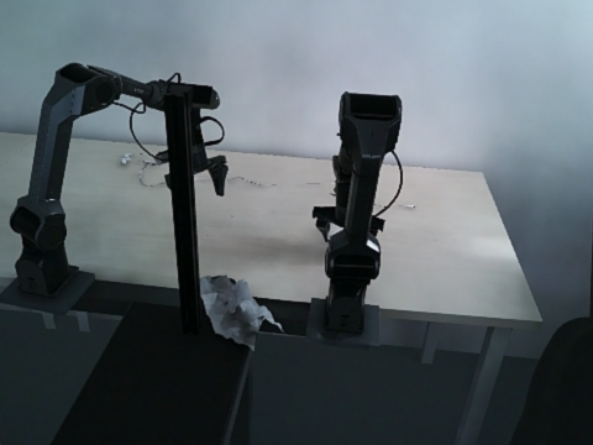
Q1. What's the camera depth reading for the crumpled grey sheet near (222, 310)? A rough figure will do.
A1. 1.1 m

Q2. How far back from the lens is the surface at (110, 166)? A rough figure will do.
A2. 1.7 m

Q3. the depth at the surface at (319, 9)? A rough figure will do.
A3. 1.6 m

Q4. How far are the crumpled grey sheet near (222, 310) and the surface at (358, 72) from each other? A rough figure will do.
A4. 0.9 m

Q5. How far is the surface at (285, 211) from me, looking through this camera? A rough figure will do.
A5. 1.5 m

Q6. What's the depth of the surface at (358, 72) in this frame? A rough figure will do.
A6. 1.6 m

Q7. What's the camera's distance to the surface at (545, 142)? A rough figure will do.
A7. 1.7 m

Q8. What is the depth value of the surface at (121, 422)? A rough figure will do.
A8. 0.9 m

